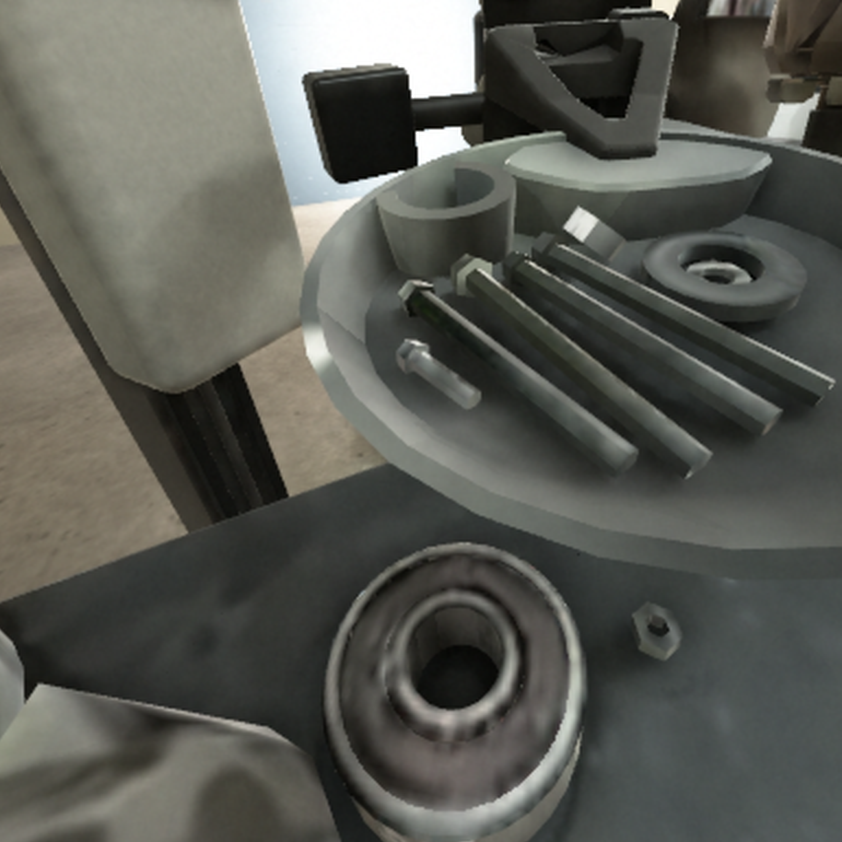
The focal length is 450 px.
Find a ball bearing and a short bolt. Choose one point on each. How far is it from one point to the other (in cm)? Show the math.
Ball bearing: at (403, 762), depth: about 6.8 cm
Short bolt: at (429, 366), depth: about 7.8 cm
Offset across the image: about 6.1 cm
Depth offset = 7.8 - 6.8 = 1.0 cm
Straight-line distance = sqrt(offset across the image^2 + depth offset^2) = sqrt(6.1^2 + 1.0^2) = 6.2 cm
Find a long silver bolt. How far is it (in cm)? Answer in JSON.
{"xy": [530, 388], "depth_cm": 7.1}
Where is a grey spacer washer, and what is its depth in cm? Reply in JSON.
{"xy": [716, 298], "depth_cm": 8.7}
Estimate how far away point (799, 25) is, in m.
0.211
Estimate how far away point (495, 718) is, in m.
0.072
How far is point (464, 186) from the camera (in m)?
0.117
